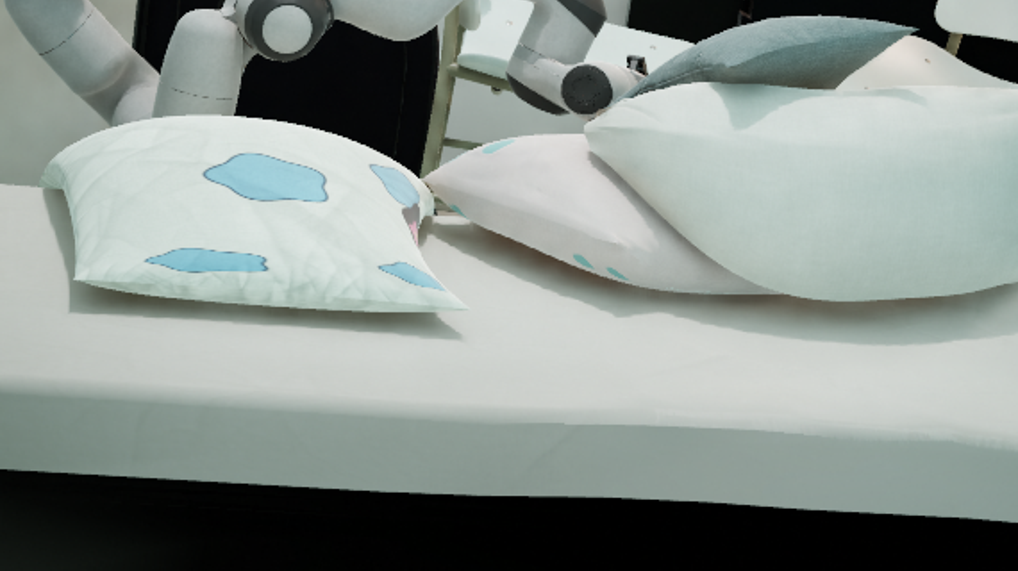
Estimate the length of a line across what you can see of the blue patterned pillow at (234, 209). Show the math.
Real span ≈ 43.8 cm
Endpoints: (66, 197), (419, 223)
Apparent span = √((419 - 66)² + (223 - 197)²) = 354 px
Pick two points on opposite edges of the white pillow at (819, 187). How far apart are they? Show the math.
Real span ≈ 26.9 cm
Endpoints: (818, 299), (821, 89)
Apparent span = √((821 - 818)² + (299 - 89)²) = 210 px
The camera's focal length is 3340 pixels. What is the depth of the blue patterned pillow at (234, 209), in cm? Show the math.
Depth = focal length × real span / apparent span = 3340 × 43.8 / 354 = 413.3 cm
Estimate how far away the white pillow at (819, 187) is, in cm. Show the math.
Depth = focal length × real span / apparent span = 3340 × 26.9 / 210 = 427.8 cm
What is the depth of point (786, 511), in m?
3.768
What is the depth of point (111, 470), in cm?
357.4
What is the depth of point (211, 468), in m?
3.594
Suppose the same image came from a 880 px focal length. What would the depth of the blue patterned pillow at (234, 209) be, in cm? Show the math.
Depth = focal length × real span / apparent span = 880 × 43.8 / 354 = 108.9 cm
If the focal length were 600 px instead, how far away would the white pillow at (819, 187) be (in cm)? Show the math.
Depth = focal length × real span / apparent span = 600 × 26.9 / 210 = 76.9 cm
